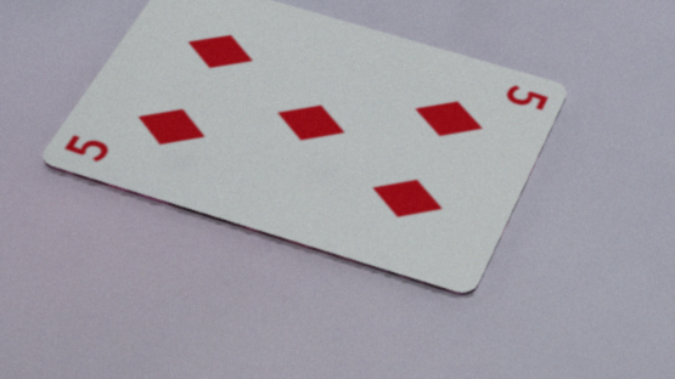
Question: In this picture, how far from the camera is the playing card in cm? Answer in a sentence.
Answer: The camera is separated from the playing card by 39.2 centimeters.

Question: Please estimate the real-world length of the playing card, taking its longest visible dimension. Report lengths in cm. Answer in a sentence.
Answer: The longest side of the playing card is approximately 8.6 centimeters.

